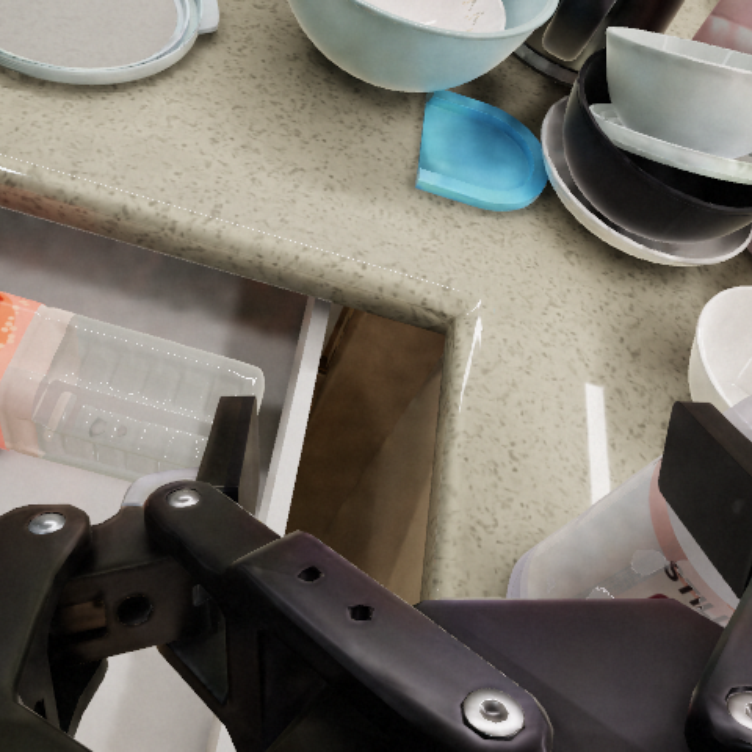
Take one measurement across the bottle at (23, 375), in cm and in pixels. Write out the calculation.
Physical size ≈ 9.7 cm
Endpoints: (3, 449), (44, 304)
Size in pixels = sqrt((44 - 3)^2 + (449 - 304)^2) = 151 px
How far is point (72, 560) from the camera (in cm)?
10.2
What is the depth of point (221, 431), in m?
0.14
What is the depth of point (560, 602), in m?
0.10
